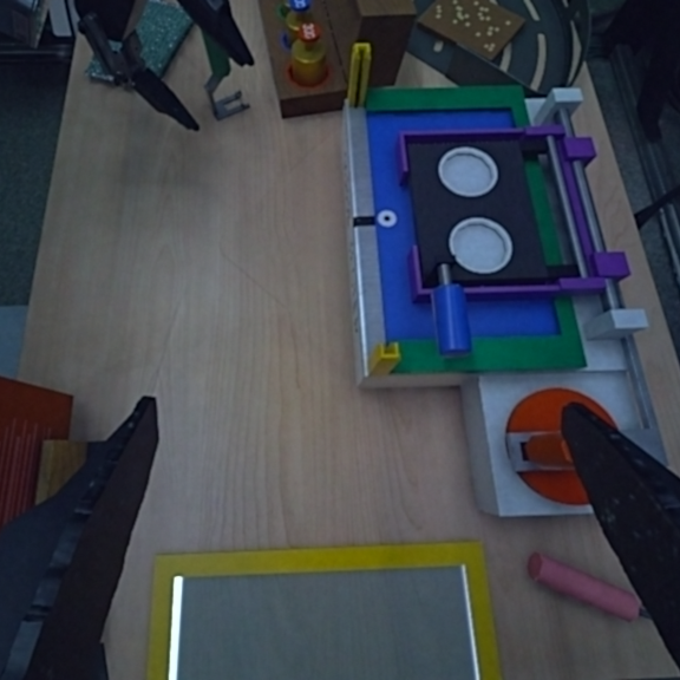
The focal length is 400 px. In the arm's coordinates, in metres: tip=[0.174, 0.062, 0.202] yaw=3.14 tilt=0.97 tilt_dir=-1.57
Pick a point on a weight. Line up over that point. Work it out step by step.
Weight: at (314, 60)
Going straight down, the gripper lands at: (325, 433)
Error right in the picture: about -0.010 m
Error up in the picture: about 0.359 m
Picture right, in the arm's axes = (cos(yaw), sin(yaw)) = (cos(3.14), sin(3.14)) = (-1.000, 0.002)
Picture up, in the arm's axes = (-sin(yaw), cos(yaw)) = (-0.002, -1.000)
Move = error right * picture right + error up * picture up = -0.010 * (-1.000, 0.002) + 0.359 * (-0.002, -1.000) = (0.009, -0.359) m
Goal = tip + move = (0.174, 0.062) + (0.009, -0.359) = (0.183, -0.297) m
Distance to move = sqrt(0.009^2 + (-0.359)^2) = 0.359 m
Already lined up (within 0.02 m)? 0.359 >= 0.02, so no
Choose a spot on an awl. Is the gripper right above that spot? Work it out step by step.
Awl: at (616, 599)
Going straight down, the gripper lands at: (325, 433)
Error right in the picture: about 0.210 m
Error up in the picture: about -0.119 m
Picture right, in the arm's axes = (cos(yaw), sin(yaw)) = (cos(3.14), sin(3.14)) = (-1.000, 0.002)
Picture up, in the arm's axes = (-sin(yaw), cos(yaw)) = (-0.002, -1.000)
Move = error right * picture right + error up * picture up = 0.210 * (-1.000, 0.002) + (-0.119) * (-0.002, -1.000) = (-0.210, 0.119) m
Goal = tip + move = (0.174, 0.062) + (-0.210, 0.119) = (-0.036, 0.181) m
Distance to move = sqrt((-0.210)^2 + 0.119^2) = 0.241 m
Lined up (within 0.02 m)? 0.241 >= 0.02, so no
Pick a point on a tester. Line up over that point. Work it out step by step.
Tester: at (524, 181)
Going straight down, the gripper lands at: (325, 433)
Error right in the picture: about 0.162 m
Error up in the picture: about 0.195 m
Picture right, in the arm's axes = (cos(yaw), sin(yaw)) = (cos(3.14), sin(3.14)) = (-1.000, 0.002)
Picture up, in the arm's axes = (-sin(yaw), cos(yaw)) = (-0.002, -1.000)
Move = error right * picture right + error up * picture up = 0.162 * (-1.000, 0.002) + 0.195 * (-0.002, -1.000) = (-0.162, -0.195) m
Goal = tip + move = (0.174, 0.062) + (-0.162, -0.195) = (0.012, -0.133) m
Distance to move = sqrt((-0.162)^2 + (-0.195)^2) = 0.254 m
Already lined up (within 0.02 m)? 0.254 >= 0.02, so no
